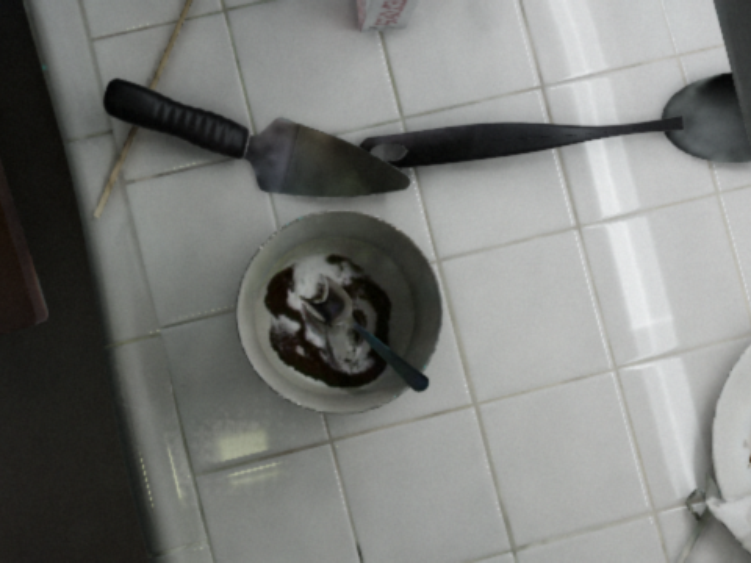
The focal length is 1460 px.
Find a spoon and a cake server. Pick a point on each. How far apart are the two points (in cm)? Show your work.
Spoon: pixel (330, 310), depth: about 108.0 cm
Cake server: pixel (291, 166), depth: about 109.9 cm
Offset in the image plane: about 11.2 cm
Depth offset = 109.9 - 108.0 = 1.9 cm
Total distance = sqrt(offset in the image plane^2 + depth offset^2) = sqrt(11.2^2 + 1.9^2) = 11.4 cm
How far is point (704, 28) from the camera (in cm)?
113.7
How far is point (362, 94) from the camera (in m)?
1.111
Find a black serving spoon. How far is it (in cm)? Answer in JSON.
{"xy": [715, 135], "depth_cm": 112.8}
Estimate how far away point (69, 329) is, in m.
1.997
